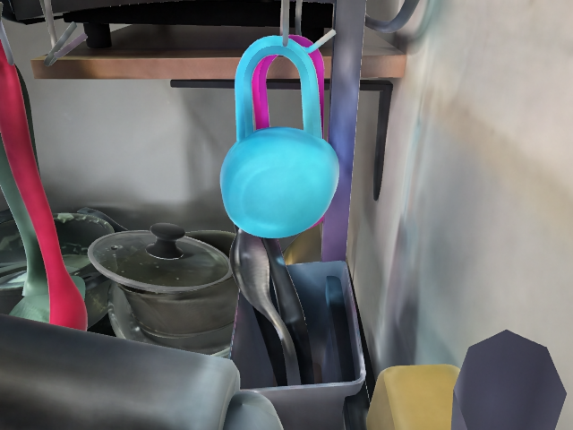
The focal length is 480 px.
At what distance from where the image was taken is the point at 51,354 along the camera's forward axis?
0.446ft

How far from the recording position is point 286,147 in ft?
0.893

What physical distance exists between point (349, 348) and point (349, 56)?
0.569 feet

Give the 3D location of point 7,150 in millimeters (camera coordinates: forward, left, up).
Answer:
(282, 165, 38)

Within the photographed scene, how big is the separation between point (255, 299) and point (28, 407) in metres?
0.201

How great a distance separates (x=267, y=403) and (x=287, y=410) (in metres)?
0.128

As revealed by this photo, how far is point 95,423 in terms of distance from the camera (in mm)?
128

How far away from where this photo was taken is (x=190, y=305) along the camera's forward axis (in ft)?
1.834

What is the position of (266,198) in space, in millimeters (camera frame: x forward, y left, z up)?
(278, 12, 10)

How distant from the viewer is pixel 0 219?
27.84 inches

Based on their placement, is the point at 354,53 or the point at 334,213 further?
the point at 334,213

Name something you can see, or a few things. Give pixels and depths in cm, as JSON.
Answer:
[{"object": "red spoon", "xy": [20, 150], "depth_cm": 28.2}, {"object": "glass pot lid", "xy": [166, 261], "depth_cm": 59.2}, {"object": "blue measuring scoop", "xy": [268, 202], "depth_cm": 27.9}, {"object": "metal spoon", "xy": [253, 255], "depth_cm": 33.6}]

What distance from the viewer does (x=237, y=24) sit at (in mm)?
373

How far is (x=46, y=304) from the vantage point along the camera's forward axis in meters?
0.368

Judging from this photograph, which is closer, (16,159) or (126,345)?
(126,345)

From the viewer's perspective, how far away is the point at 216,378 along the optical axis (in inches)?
5.18

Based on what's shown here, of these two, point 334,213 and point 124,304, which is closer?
point 334,213

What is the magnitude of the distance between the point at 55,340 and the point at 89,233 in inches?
24.79
